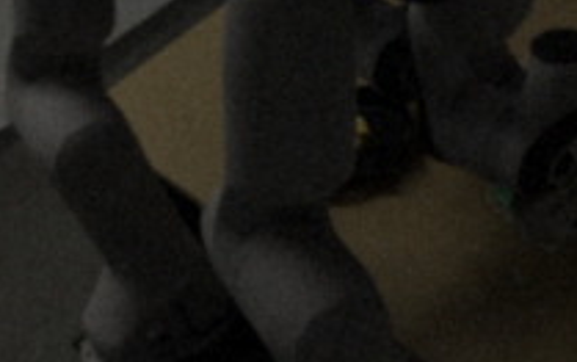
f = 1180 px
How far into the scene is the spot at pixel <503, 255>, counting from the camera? From where the picture was taken, the spot at pixel <503, 255> is about 148 centimetres away.
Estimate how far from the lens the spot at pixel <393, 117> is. The distance between the lens and the spot at pixel <393, 117> is 176 centimetres.
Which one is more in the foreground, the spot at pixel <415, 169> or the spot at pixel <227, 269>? Between the spot at pixel <227, 269> and the spot at pixel <415, 169>, the nearer to the camera turns out to be the spot at pixel <227, 269>.
